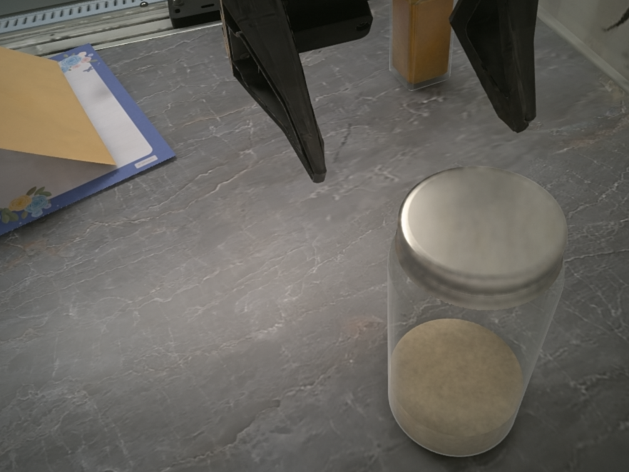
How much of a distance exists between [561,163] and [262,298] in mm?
248

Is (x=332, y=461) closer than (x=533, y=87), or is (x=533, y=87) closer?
(x=533, y=87)

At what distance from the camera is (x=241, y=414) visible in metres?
0.31

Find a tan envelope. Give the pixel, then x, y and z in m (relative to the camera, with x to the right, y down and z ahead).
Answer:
(57, 118), at (-0.224, -0.103, 0.492)

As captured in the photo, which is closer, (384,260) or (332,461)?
(332,461)

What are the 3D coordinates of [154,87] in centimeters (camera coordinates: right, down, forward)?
(-15.9, -14.7, 56.0)

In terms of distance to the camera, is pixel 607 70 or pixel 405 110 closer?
pixel 405 110

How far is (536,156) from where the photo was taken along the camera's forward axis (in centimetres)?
43.5

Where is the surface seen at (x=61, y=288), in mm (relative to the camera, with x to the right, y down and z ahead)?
(-176, 36, 391)

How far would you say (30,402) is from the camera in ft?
1.09

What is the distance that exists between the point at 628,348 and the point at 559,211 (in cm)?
16.3

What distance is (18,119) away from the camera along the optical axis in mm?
457

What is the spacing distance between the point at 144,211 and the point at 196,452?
0.664 feet

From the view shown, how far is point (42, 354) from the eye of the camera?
35.5cm

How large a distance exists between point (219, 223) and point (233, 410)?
152 millimetres

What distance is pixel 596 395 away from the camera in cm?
30.2

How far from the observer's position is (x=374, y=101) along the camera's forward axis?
1.661 ft

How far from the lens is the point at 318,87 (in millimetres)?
531
